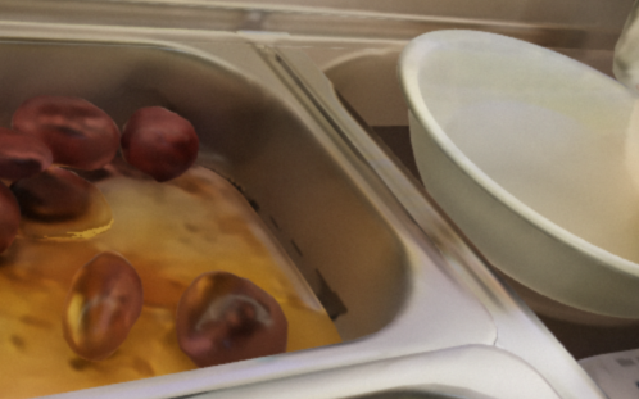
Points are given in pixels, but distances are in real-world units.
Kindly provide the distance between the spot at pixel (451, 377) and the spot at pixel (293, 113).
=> Just about 199 mm.
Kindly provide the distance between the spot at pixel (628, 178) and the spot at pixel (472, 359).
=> Just about 329 mm.
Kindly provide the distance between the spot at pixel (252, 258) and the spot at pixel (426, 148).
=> Just about 118 mm.
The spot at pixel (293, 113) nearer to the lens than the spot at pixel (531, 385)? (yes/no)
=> No
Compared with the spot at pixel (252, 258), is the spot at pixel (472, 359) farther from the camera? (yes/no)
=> No
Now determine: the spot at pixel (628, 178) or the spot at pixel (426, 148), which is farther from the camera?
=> The spot at pixel (628, 178) is further away.
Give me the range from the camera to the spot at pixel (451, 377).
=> That's 393 mm.
